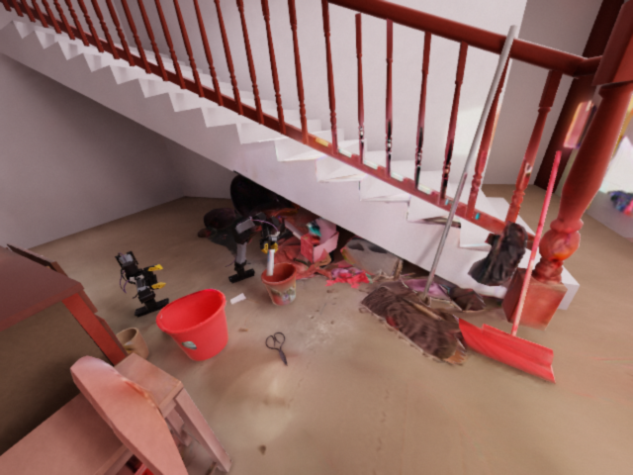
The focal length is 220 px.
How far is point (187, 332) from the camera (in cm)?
100.4
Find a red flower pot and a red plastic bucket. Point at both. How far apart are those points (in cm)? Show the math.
Red flower pot: at (277, 286), depth ≈ 137.1 cm
Red plastic bucket: at (188, 316), depth ≈ 125.4 cm
Difference across the image ≈ 50.1 cm
Depth difference = 137.1 - 125.4 = 11.7 cm
Distance = sqrt(difference across the image^2 + depth difference^2) = sqrt(50.1^2 + 11.7^2) = 51.4 cm
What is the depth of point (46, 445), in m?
0.484
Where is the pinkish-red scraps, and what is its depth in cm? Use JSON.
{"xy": [354, 283], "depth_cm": 159.3}
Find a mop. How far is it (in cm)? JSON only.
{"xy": [443, 338], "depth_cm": 111.5}
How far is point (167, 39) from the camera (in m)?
1.516
